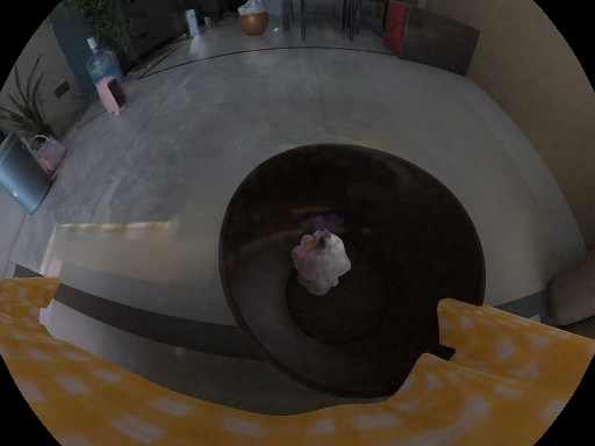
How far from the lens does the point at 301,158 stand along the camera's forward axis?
0.28 m

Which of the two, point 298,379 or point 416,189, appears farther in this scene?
point 416,189

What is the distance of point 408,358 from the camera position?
0.19 metres

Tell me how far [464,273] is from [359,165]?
0.20 metres

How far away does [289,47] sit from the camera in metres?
1.20

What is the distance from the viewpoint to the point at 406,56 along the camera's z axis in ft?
3.59

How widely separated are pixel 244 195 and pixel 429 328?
0.27m

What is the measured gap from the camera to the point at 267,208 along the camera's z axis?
0.963 feet

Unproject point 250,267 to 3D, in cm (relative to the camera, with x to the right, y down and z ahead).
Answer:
(-5.6, 5.3, 26.0)

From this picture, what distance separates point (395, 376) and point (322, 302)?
0.793ft

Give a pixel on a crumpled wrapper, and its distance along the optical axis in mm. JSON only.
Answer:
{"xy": [316, 273], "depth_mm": 305}

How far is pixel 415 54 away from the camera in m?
1.06

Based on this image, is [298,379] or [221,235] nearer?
[298,379]

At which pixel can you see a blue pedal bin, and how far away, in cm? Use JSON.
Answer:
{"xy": [49, 180], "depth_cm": 62.9}

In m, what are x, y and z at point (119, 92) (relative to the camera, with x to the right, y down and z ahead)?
(-0.992, -0.727, 0.811)

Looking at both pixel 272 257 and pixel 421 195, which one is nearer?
pixel 421 195

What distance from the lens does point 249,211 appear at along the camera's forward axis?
0.851 ft

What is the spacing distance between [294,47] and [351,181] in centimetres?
144.2

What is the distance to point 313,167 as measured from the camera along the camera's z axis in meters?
0.30
